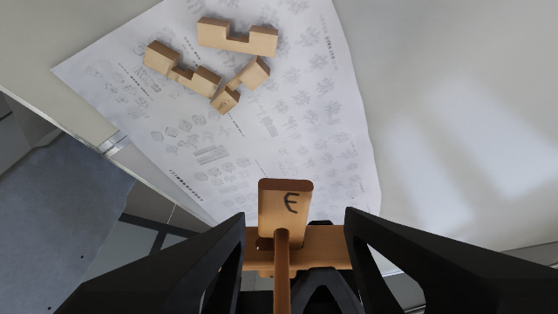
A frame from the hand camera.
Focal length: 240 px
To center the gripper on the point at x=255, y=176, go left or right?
Left
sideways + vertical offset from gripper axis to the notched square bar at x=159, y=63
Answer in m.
Left by 0.121m, up by 0.078m
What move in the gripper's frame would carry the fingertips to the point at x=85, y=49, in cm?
Left by 19.9cm, up by 9.2cm, forward by 15.5cm
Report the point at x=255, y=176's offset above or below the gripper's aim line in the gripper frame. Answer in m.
Down by 0.077m
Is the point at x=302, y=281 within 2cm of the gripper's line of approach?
No
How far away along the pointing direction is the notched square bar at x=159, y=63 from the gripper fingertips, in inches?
About 5.6in
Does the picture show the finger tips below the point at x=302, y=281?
No
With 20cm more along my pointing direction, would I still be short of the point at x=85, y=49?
No
